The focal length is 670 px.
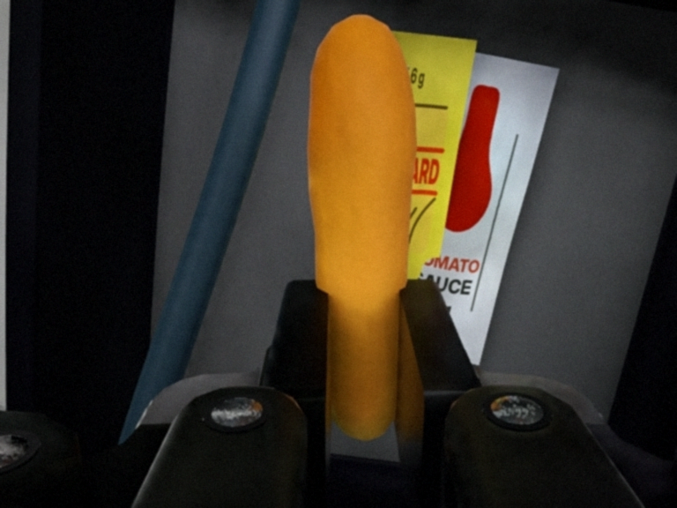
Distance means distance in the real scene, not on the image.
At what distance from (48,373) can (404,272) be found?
8.7cm

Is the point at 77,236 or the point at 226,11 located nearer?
the point at 77,236

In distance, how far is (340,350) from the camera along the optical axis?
3.71 inches

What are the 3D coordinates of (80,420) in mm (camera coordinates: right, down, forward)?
(-61, 39, 159)

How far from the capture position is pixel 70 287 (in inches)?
5.69

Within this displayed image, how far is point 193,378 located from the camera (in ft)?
0.248

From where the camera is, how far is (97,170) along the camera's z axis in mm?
147

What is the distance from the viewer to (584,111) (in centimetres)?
17.3

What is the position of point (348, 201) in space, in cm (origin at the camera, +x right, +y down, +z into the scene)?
(0.1, -0.7, 9.0)

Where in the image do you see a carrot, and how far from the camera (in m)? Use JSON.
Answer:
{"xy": [345, 219], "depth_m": 0.091}

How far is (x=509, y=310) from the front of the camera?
0.187m

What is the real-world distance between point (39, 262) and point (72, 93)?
0.110 ft

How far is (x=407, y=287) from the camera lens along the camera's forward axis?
0.095 metres

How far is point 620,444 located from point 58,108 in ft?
0.368

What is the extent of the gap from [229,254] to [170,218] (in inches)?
0.72

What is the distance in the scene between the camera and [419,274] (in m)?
0.180

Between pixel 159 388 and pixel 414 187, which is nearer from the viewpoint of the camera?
pixel 159 388

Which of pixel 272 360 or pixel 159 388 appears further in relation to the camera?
pixel 159 388
